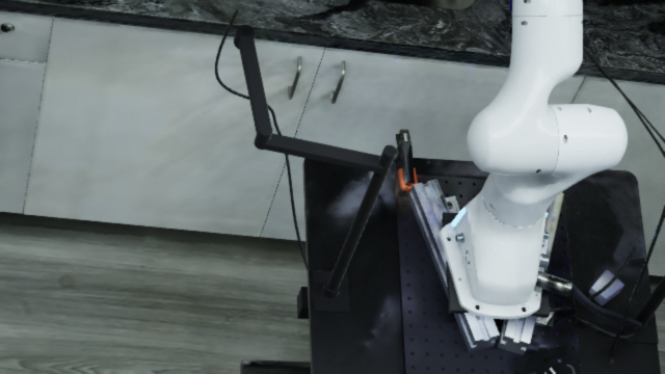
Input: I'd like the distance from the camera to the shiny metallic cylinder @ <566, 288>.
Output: 3.82 metres
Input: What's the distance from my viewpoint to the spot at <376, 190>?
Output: 3.53 metres
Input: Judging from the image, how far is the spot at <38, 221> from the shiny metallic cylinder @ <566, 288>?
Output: 1.34 metres
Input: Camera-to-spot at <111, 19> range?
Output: 3.98 metres
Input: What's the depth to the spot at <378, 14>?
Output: 4.06 metres
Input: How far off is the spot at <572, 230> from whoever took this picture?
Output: 4.01 metres
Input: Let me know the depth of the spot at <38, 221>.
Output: 4.72 metres
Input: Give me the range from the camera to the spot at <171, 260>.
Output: 4.73 metres
